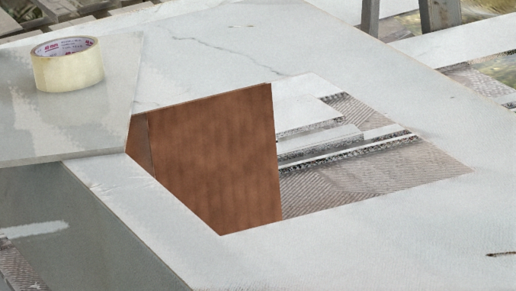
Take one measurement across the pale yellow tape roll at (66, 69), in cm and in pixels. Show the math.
Actual size ≈ 9.0 cm
Edge pixels: (33, 70), (101, 57)
Apparent size = √((101 - 33)² + (70 - 57)²) = 69 px
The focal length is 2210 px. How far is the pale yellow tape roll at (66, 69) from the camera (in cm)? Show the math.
Depth = focal length × actual size / apparent size = 2210 × 9.0 / 69 = 288.3 cm
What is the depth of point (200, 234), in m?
2.307
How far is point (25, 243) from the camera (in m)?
2.863
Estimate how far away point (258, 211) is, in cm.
301.6
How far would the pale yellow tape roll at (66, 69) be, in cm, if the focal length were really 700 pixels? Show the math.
Depth = focal length × actual size / apparent size = 700 × 9.0 / 69 = 91.3 cm
